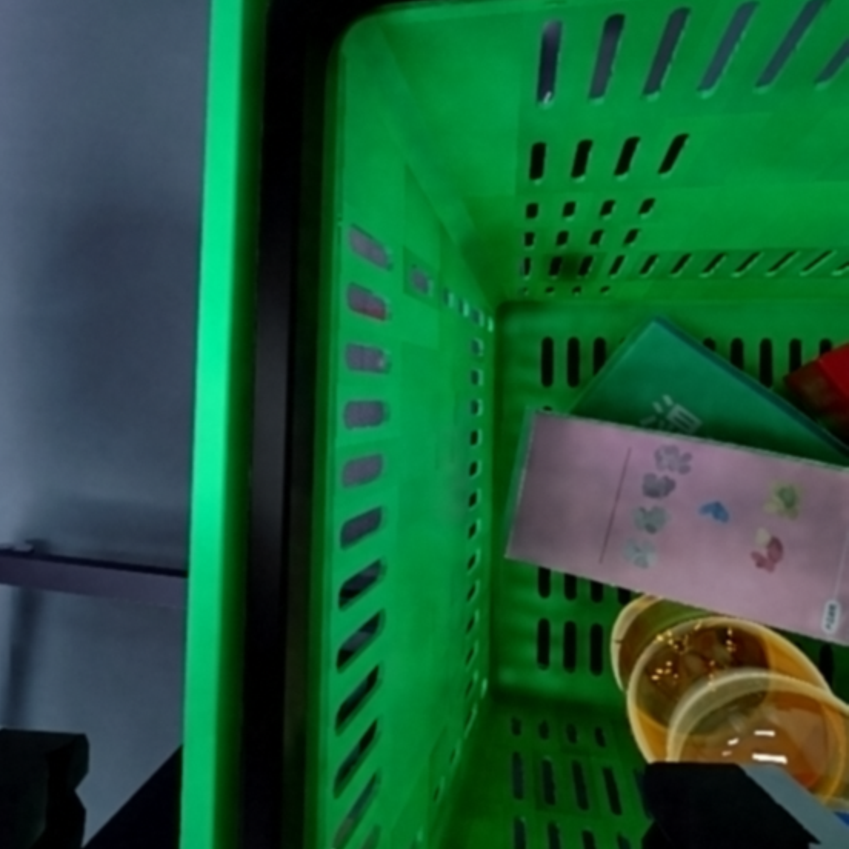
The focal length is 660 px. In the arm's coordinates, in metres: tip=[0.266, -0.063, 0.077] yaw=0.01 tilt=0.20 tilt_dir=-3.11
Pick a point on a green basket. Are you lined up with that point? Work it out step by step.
Green basket: pixel (417, 131)
Where the gripper would land: (453, 548)
Offset right in the picture ~ -0.008 m
Offset up in the picture ~ 0.121 m
Picture right, in the arm's axes = (cos(yaw), sin(yaw)) = (cos(0.01), sin(0.01)) = (1.000, 0.010)
Picture up, in the arm's axes = (-sin(yaw), cos(yaw)) = (-0.010, 1.000)
Move = offset right * picture right + offset up * picture up = -0.008 * (1.000, 0.010) + 0.121 * (-0.010, 1.000) = (-0.009, 0.121) m
Target = tip + move = (0.266, -0.063) + (-0.009, 0.121) = (0.257, 0.058) m
Distance to move = sqrt((-0.009)**2 + 0.121**2) = 0.121 m
Lined up (within 0.02 m)? 0.121 >= 0.02, so no
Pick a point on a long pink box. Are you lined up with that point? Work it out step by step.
Long pink box: pixel (669, 486)
Where the gripper would land: (453, 548)
Offset right in the picture ~ 0.067 m
Offset up in the picture ~ 0.028 m
Picture right, in the arm's axes = (cos(yaw), sin(yaw)) = (cos(0.01), sin(0.01)) = (1.000, 0.010)
Picture up, in the arm's axes = (-sin(yaw), cos(yaw)) = (-0.010, 1.000)
Move = offset right * picture right + offset up * picture up = 0.067 * (1.000, 0.010) + 0.028 * (-0.010, 1.000) = (0.067, 0.029) m
Target = tip + move = (0.266, -0.063) + (0.067, 0.029) = (0.333, -0.034) m
Distance to move = sqrt(0.067**2 + 0.029**2) = 0.073 m
Lined up (within 0.02 m)? 0.073 >= 0.02, so no
